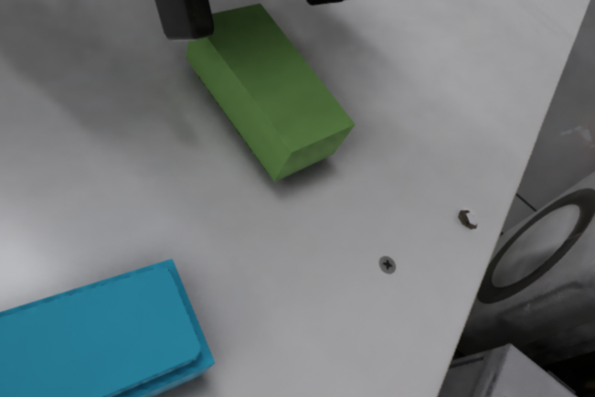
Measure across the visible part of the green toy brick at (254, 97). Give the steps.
True span: about 3.7 cm
Edges: (228, 118), (304, 59)
Span in pixels = sqrt((304 - 228)^2 + (118 - 59)^2) = 96 px
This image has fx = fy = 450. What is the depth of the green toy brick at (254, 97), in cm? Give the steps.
Distance = focal length * true span / span in pixels = 450 * 3.7 / 96 = 17.3 cm
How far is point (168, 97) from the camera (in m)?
0.176
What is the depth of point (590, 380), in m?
1.022
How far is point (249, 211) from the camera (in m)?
0.165
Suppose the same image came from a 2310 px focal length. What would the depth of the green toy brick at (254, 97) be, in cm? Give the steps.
Distance = focal length * true span / span in pixels = 2310 * 3.7 / 96 = 89.0 cm
